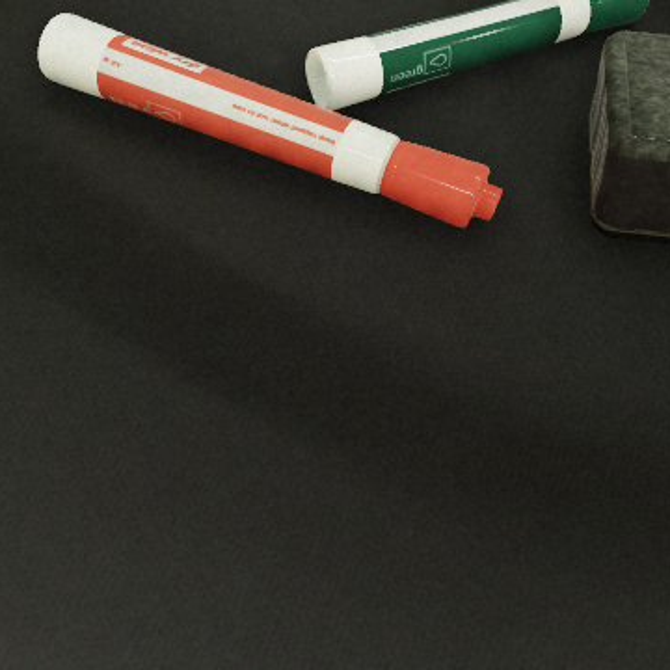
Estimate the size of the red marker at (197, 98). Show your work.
Real span ≈ 9.2 cm
Edges: (40, 39), (385, 168)
Apparent span = √((385 − 40)² + (168 − 39)²) = 368 px
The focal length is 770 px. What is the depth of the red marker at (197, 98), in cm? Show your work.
Distance from the camera = focal length × real span ÷ apparent span = 770 × 9.2 ÷ 368 = 19.2 cm
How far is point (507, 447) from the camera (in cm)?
17.1
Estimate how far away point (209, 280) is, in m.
0.185
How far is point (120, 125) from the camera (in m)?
0.203
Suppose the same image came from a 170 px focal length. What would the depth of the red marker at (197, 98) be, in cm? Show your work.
Distance from the camera = focal length × real span ÷ apparent span = 170 × 9.2 ÷ 368 = 4.2 cm
